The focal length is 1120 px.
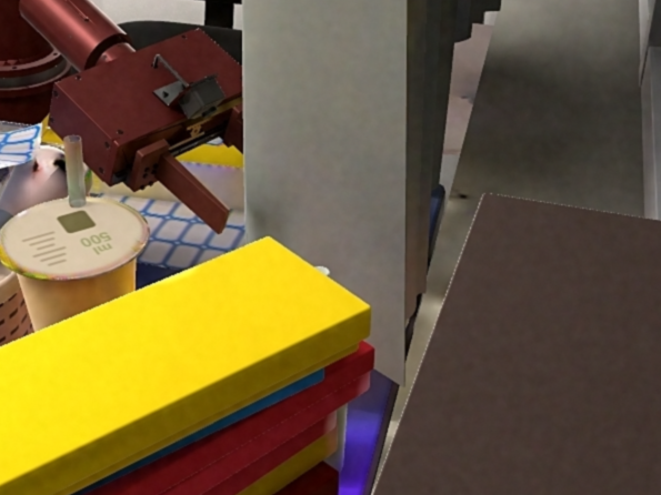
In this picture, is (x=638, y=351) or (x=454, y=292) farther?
(x=454, y=292)

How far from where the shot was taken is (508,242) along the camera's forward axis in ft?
1.653

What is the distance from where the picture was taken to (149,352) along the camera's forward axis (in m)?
0.490

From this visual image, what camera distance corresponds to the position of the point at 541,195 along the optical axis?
1.043 metres

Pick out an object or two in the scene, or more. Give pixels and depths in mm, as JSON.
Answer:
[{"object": "yellow block", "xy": [163, 349], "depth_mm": 492}, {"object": "yellow drink cup", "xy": [70, 269], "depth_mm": 688}]

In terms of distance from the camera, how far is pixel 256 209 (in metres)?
0.712

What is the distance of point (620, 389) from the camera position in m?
0.420

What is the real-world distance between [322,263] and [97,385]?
10.22 inches

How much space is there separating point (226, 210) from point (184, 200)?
3.9 cm

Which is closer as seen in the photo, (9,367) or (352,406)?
(9,367)

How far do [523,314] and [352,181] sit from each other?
0.221m

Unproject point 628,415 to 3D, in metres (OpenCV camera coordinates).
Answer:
(0.106, 0.060, 0.408)

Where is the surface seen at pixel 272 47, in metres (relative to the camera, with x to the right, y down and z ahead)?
(-0.033, -0.115, 0.642)

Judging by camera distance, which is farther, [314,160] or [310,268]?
[314,160]

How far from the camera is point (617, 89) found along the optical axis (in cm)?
124.2

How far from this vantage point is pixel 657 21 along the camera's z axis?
1200mm

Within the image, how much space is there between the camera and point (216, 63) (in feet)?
2.813

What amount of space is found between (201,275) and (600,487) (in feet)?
0.764
